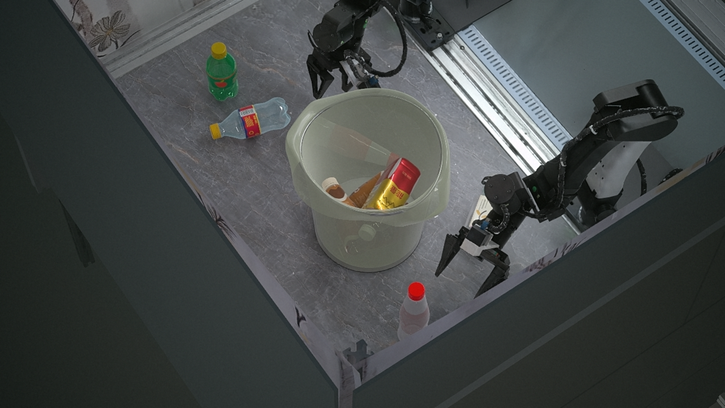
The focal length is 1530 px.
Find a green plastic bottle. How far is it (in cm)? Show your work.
Location: (217, 78)
Edge pixels: (207, 78), (237, 74)
Apparent size = √((237 - 207)² + (78 - 74)²) = 30 px
Physical size ≈ 6.1 cm
Distance = focal length · physical size / apparent size = 1530 · 6.1 / 30 = 311.1 cm
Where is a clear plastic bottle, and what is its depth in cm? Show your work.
Location: (253, 120)
Edge pixels: (219, 129), (287, 110)
Apparent size = √((287 - 219)² + (129 - 110)²) = 71 px
Physical size ≈ 14.2 cm
Distance = focal length · physical size / apparent size = 1530 · 14.2 / 71 = 306.0 cm
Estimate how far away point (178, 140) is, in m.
3.112
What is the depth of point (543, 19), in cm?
325.5
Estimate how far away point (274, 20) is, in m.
3.259
